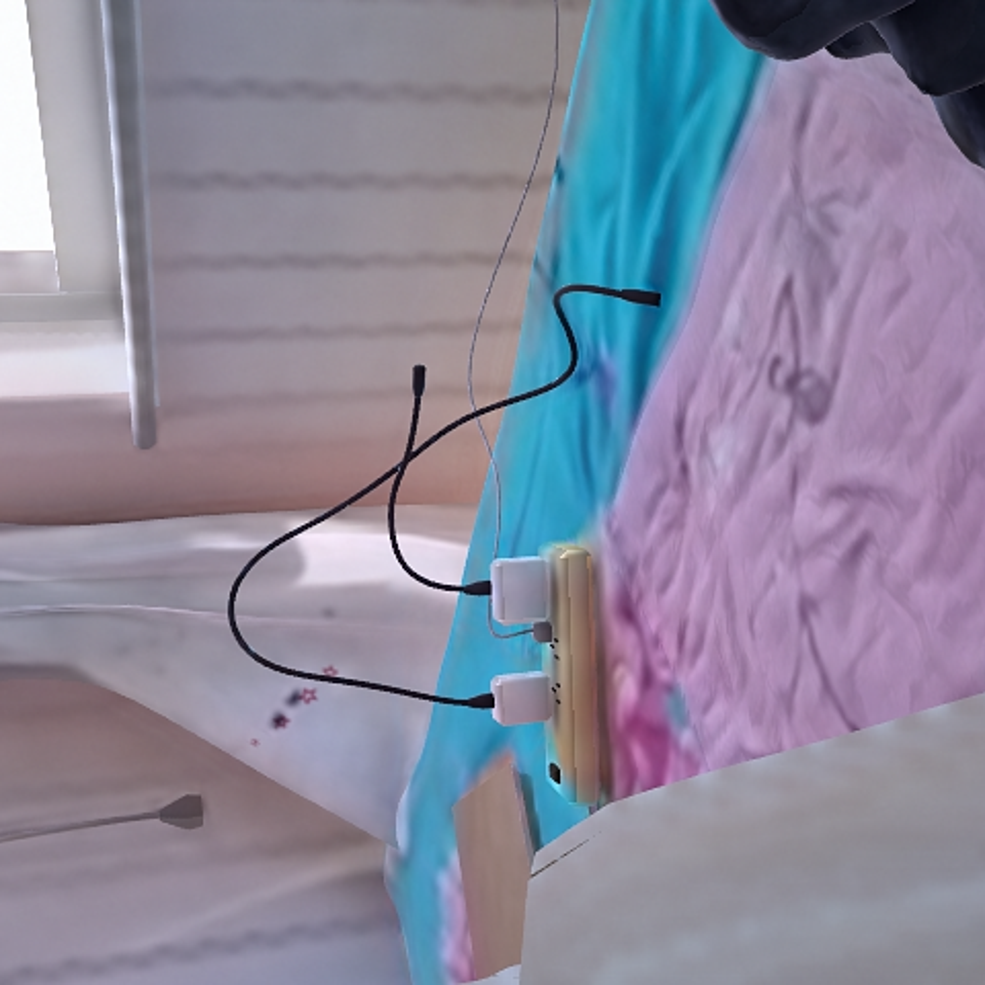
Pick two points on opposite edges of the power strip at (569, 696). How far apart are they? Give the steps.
Physical size ≈ 18.6 cm
Edge pixels: (564, 541), (574, 805)
Size in the image = √((574 − 564)² + (805 − 541)²) = 264 px
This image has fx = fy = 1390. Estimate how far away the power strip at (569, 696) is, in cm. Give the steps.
Depth = focal length × physical size ÷ size in the image = 1390 × 18.6 ÷ 264 = 97.9 cm
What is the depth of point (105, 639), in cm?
169.7
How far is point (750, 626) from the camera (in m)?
0.703
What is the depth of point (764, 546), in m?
0.675
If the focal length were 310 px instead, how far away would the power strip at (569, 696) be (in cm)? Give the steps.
Depth = focal length × physical size ÷ size in the image = 310 × 18.6 ÷ 264 = 21.8 cm
